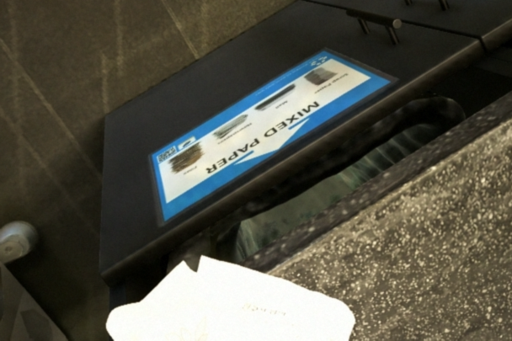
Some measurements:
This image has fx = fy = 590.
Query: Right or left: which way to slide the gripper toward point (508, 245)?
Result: right
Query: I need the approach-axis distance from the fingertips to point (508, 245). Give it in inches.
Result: 13.4
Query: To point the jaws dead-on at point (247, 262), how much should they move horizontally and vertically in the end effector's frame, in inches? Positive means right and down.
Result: (-0.7, 6.5)
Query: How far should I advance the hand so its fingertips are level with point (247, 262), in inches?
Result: 12.4
